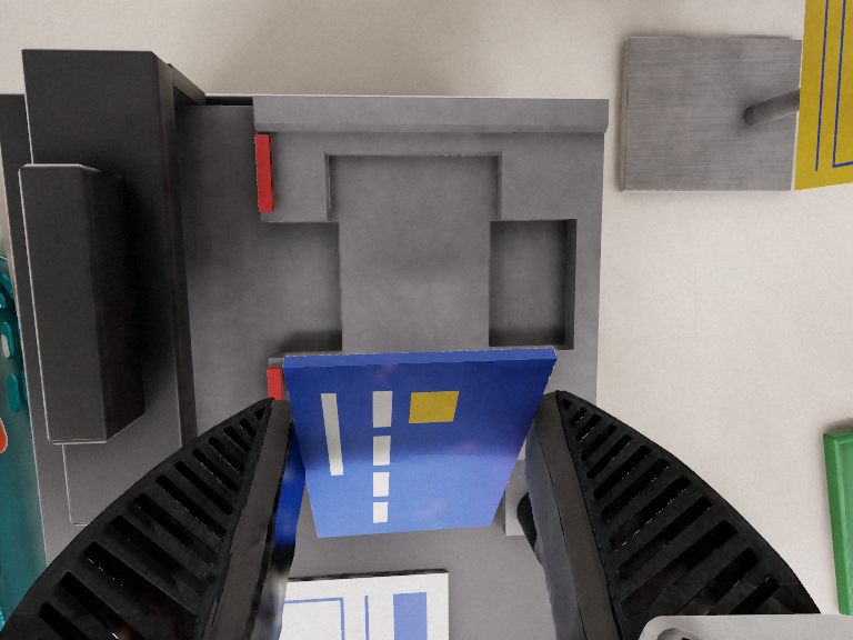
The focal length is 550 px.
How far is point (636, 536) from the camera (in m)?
0.099
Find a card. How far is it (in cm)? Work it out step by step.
Position in the image: (433, 416)
Edge pixels: (298, 447), (525, 439)
Apparent size = √((525 − 298)² + (447 − 439)²) = 227 px
True size ≈ 5.4 cm
Depth = focal length × true size / apparent size = 550 × 5.4 / 227 = 13.1 cm
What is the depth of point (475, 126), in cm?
18.0
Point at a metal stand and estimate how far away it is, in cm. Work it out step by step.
Position in the image: (734, 115)
Edge pixels: (620, 113), (796, 117)
Apparent size = √((796 − 620)² + (117 − 113)²) = 176 px
True size ≈ 11.1 cm
Depth = focal length × true size / apparent size = 550 × 11.1 / 176 = 34.7 cm
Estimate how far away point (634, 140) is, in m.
0.334
